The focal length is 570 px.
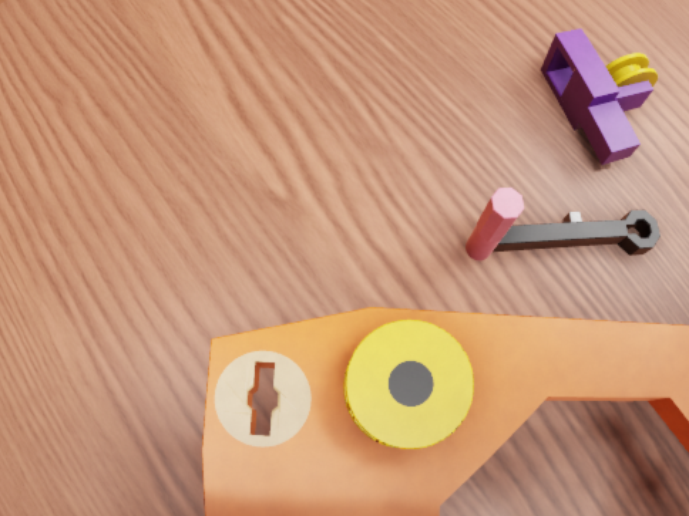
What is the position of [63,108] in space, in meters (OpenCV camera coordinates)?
(-0.154, -0.085, 0.281)

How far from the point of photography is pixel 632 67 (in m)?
0.250

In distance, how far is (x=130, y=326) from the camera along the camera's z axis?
0.801 feet

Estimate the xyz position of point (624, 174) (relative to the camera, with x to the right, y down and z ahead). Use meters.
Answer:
(0.142, -0.044, 0.263)

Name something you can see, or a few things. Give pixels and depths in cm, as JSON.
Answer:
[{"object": "lever", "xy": [480, 242], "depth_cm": 23.0}, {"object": "purple branching block", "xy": [597, 86], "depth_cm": 24.1}]

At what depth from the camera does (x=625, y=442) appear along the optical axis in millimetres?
225

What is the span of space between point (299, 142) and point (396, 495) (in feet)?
0.579

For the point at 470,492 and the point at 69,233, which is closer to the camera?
the point at 470,492

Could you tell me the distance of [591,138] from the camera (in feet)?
0.837

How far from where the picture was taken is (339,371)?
156 millimetres

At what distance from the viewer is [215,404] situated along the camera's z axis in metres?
0.151

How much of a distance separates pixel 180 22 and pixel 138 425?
21.9 centimetres

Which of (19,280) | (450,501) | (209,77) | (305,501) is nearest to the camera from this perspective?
(305,501)

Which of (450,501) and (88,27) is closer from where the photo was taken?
(450,501)

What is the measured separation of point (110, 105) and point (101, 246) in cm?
8.1

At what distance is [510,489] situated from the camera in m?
0.221

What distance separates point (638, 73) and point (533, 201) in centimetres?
8.5

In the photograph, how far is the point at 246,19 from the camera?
294mm
